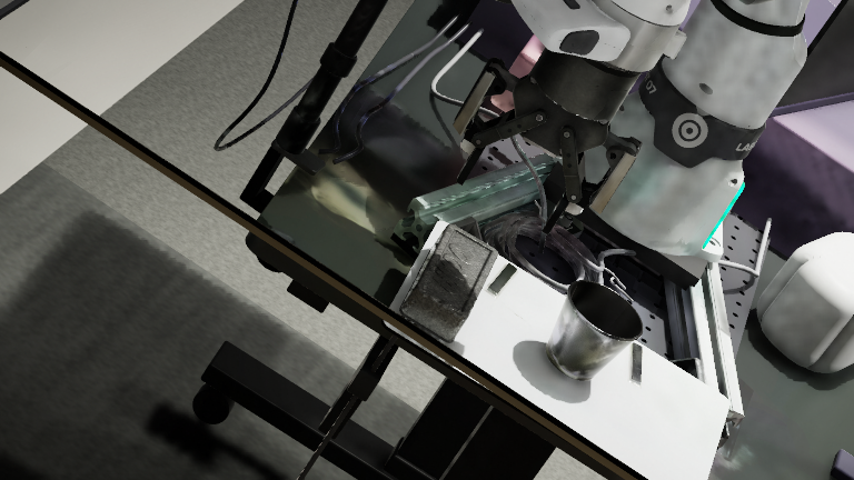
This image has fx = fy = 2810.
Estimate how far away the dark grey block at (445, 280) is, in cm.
237.1
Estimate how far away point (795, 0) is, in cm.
247.2
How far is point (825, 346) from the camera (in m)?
2.681
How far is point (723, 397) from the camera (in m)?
2.450
